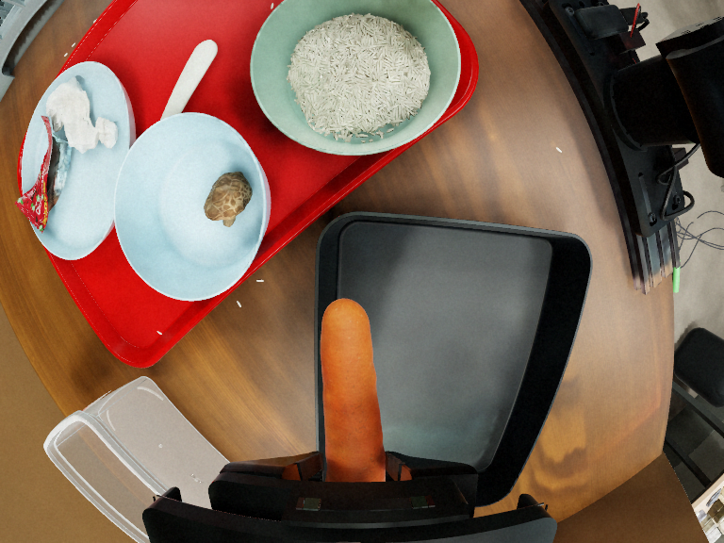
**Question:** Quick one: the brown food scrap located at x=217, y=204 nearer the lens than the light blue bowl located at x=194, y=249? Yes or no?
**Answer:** yes

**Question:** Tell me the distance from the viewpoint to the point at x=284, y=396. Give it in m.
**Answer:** approx. 0.265 metres

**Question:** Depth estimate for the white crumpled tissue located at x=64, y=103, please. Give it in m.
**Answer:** approx. 0.176 metres

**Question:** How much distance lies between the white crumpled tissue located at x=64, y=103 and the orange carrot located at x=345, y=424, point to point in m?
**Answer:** approx. 0.352 metres

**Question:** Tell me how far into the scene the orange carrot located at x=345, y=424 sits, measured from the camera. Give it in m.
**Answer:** approx. 0.111 metres

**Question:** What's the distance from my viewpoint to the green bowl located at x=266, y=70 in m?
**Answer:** approx. 0.164 metres

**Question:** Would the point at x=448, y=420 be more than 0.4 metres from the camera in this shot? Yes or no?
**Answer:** no

